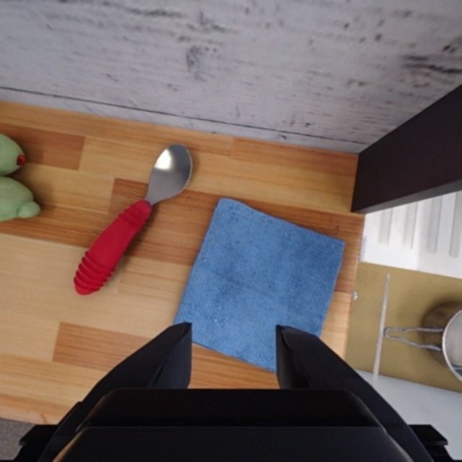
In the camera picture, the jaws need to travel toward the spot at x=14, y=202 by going up.
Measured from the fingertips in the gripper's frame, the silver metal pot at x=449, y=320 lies 25.1 cm to the right, 4.4 cm down and 11.1 cm forward.
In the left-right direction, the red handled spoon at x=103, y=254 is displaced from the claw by 8.9 cm to the left.
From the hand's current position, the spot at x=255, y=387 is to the right.
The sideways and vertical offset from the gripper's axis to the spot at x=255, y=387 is 1.8 cm to the right and 6.1 cm down.
